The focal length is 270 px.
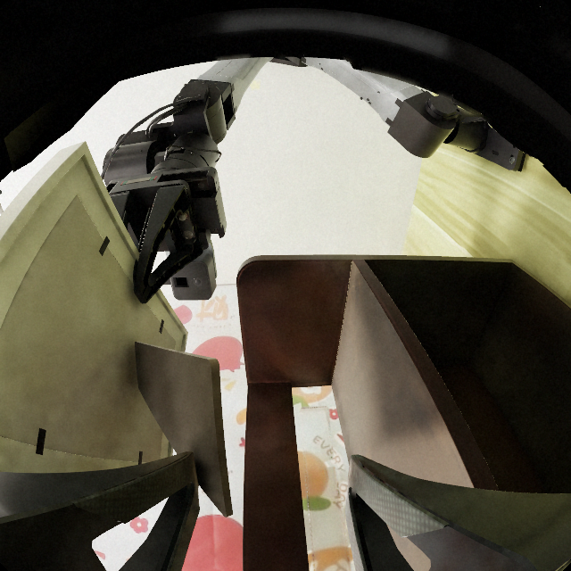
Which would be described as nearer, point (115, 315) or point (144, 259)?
point (115, 315)

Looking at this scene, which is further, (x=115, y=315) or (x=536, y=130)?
(x=115, y=315)

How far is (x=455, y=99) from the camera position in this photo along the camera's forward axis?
11mm

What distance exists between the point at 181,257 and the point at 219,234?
46 millimetres

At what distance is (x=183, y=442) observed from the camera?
0.278 ft

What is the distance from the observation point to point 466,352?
370mm

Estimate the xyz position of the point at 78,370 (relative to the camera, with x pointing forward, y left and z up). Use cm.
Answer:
(9.7, 9.6, -3.9)

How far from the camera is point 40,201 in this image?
0.235 feet

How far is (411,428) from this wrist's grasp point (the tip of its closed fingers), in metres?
0.110

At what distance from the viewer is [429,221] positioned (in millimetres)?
530

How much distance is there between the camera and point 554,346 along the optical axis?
209 mm

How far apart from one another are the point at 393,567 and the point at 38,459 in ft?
0.413

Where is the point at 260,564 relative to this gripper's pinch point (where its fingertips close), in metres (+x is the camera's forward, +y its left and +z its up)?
(0.079, 0.018, -0.191)

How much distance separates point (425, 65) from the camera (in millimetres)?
13

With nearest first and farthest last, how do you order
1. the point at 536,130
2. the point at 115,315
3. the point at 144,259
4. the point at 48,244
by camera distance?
1. the point at 536,130
2. the point at 48,244
3. the point at 115,315
4. the point at 144,259

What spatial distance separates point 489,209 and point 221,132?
41.2 centimetres

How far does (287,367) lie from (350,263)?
0.162 metres

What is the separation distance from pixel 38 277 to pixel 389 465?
240 millimetres

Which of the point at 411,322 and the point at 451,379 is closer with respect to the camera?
the point at 411,322

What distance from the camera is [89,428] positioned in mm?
97

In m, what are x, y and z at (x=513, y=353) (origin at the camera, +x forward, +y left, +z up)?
(0.282, -0.318, -0.095)

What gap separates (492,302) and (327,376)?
0.267 metres

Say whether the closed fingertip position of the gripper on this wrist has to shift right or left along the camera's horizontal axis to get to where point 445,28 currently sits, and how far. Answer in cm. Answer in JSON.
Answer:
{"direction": "right", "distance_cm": 2.3}

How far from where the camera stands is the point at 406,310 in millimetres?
316

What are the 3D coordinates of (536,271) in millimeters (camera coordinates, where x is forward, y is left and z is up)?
(254, -331, 18)

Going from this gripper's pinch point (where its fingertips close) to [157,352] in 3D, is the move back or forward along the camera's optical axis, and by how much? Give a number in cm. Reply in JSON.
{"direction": "forward", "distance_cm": 2.9}

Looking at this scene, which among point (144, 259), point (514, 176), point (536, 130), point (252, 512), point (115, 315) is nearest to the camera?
point (536, 130)
